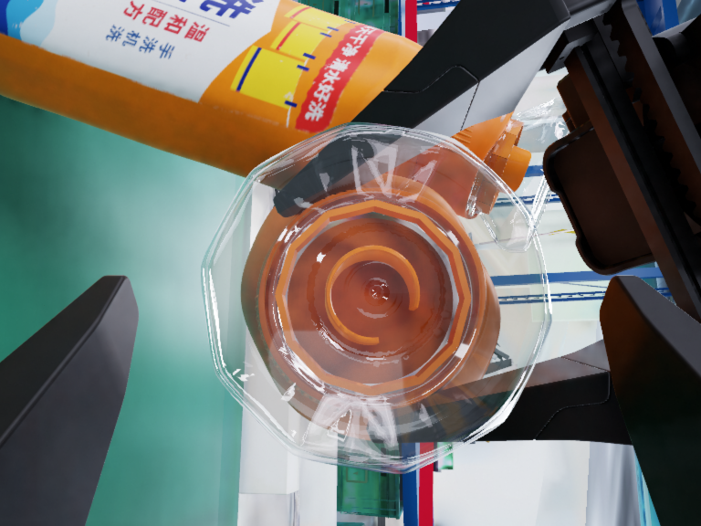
Could you check if pixel column 243, row 439 is closer to the camera than 30 cm? Yes or no?
No.
Could you check if pixel column 254, row 20 is closer to the camera than 10 cm? Yes or no?
No.
Could you check if pixel column 19, row 310 is closer to the camera than 50 cm? Yes or no?
Yes.
